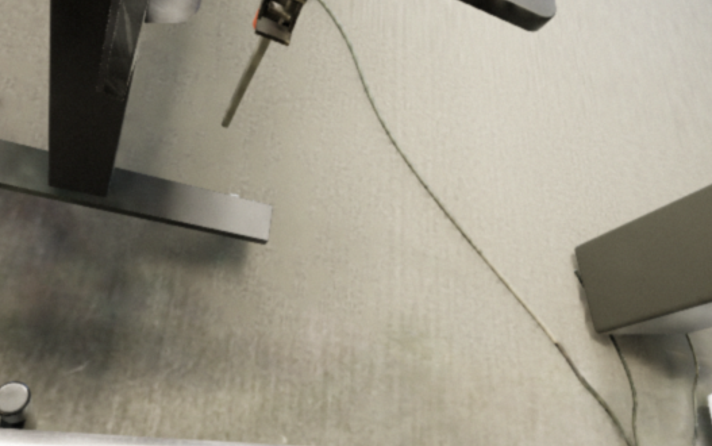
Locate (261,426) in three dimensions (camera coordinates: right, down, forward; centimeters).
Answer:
(-15.2, 32.8, 94.8)

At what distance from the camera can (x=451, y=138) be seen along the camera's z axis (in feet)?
4.50

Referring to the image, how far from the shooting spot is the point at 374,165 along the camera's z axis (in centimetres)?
123.8

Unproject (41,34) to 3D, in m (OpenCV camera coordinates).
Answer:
(-0.561, -0.338, 1.015)

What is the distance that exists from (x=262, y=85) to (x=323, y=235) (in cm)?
34.6

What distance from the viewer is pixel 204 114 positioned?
1.10 metres

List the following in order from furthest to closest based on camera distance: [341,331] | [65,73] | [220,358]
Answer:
[341,331] > [220,358] > [65,73]

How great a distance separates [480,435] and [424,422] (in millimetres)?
126

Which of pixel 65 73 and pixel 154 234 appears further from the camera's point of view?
pixel 154 234

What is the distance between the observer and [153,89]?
3.516ft

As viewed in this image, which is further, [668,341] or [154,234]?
[668,341]

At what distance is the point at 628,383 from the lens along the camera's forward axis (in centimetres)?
133.8

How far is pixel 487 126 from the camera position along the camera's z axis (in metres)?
1.44

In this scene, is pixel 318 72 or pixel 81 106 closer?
pixel 81 106

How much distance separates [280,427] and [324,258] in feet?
1.02

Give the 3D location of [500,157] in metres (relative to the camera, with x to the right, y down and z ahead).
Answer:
(0.369, -0.168, 1.422)

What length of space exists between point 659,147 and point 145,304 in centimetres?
159.2

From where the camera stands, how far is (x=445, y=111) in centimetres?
139.4

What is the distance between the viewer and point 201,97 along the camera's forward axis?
1.11 m

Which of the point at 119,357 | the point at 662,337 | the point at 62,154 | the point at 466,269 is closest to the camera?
the point at 62,154

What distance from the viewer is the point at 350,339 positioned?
1.07m

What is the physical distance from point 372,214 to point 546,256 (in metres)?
0.48

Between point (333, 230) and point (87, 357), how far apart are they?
1.565 ft
